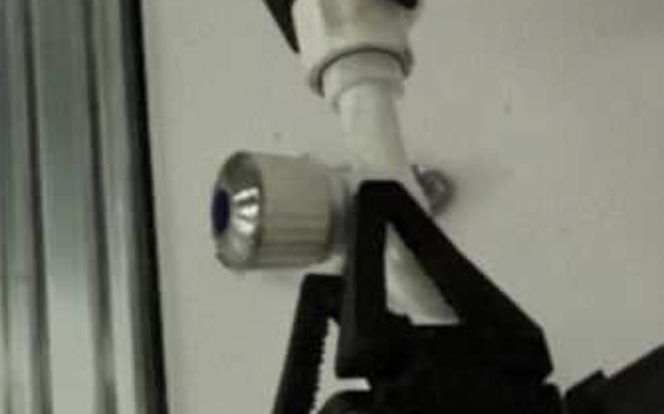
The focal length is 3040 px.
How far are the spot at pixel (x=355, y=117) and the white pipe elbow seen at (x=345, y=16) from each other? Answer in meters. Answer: Straight line: 0.04 metres.
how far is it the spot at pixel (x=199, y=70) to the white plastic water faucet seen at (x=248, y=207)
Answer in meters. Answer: Roughly 0.41 metres.
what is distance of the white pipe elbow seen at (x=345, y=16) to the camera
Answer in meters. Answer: Roughly 1.04 metres.
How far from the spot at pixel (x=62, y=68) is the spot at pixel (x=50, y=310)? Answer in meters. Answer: Just about 0.12 metres.
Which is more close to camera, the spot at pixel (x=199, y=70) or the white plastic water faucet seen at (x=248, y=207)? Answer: The white plastic water faucet seen at (x=248, y=207) is in front.
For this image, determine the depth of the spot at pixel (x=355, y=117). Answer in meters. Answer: The depth is 1.03 metres.
